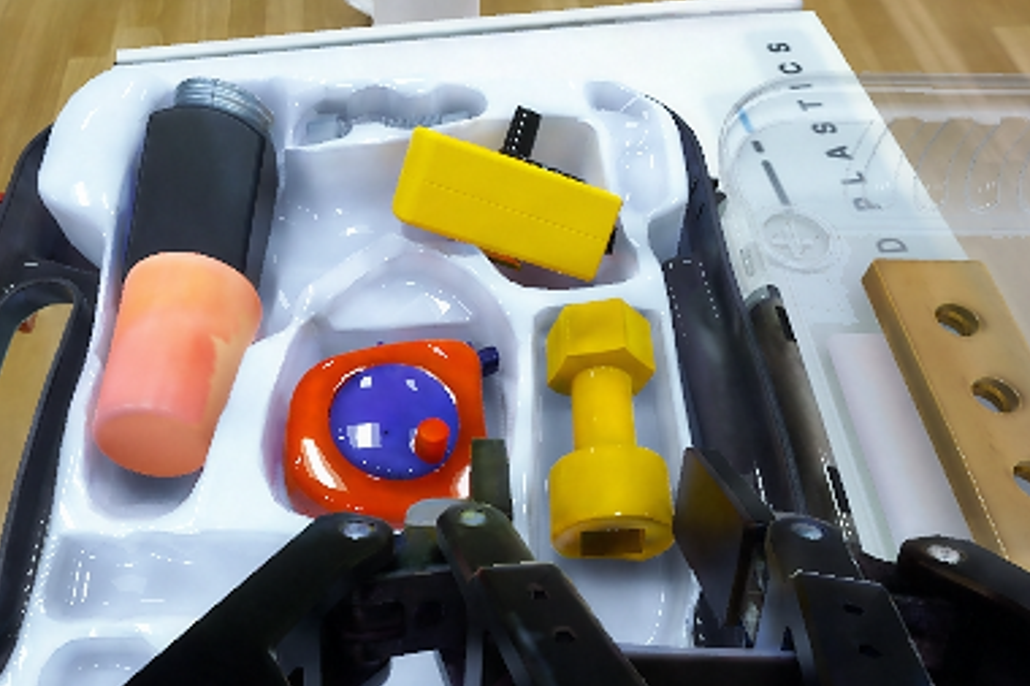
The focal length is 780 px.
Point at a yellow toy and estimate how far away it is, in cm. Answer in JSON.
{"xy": [472, 207], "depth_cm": 22.0}
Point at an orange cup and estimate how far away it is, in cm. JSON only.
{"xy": [153, 416], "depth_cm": 19.3}
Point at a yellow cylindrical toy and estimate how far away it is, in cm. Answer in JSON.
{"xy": [624, 505], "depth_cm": 17.2}
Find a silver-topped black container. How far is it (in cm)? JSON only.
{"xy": [210, 145], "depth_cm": 23.2}
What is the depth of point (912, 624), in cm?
11.9
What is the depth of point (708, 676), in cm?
9.5
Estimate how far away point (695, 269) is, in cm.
24.8
